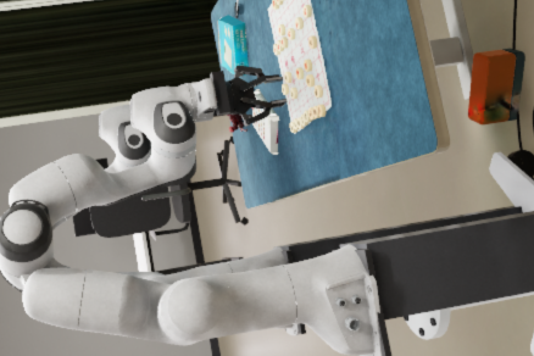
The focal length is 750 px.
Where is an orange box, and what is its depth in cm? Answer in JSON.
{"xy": [507, 70], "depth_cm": 203.0}
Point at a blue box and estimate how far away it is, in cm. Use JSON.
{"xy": [228, 32], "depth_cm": 199.9}
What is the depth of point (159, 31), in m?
2.476
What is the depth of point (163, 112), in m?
1.553
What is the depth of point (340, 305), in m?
1.354
